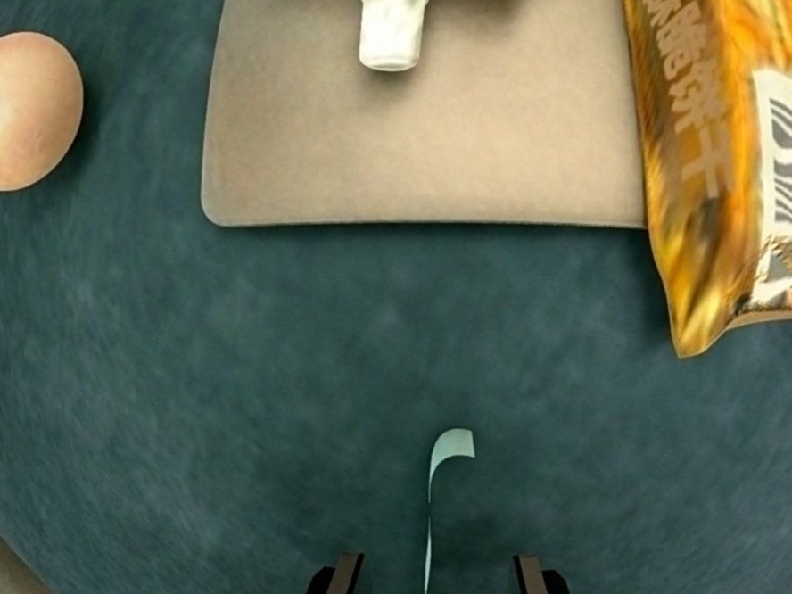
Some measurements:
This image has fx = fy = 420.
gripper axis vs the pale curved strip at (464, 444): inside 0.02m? no
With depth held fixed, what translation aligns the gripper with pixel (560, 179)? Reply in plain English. Translate 0.034m right and 0.113m up.
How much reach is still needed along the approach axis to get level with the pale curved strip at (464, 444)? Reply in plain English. About 0.030m, forward only.
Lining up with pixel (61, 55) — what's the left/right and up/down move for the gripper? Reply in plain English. About 0.140m left and 0.171m up.
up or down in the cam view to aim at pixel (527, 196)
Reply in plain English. Up.
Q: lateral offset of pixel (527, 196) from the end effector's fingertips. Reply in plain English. Maybe 0.025m right.
